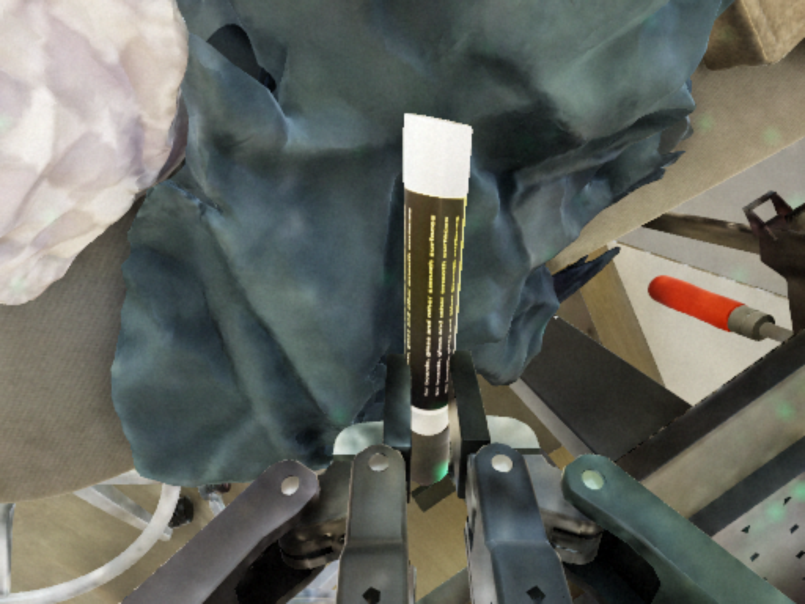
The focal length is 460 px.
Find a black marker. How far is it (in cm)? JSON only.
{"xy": [436, 194], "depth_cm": 10.6}
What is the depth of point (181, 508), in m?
1.00
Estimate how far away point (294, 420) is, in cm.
17.4
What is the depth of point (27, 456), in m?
0.17
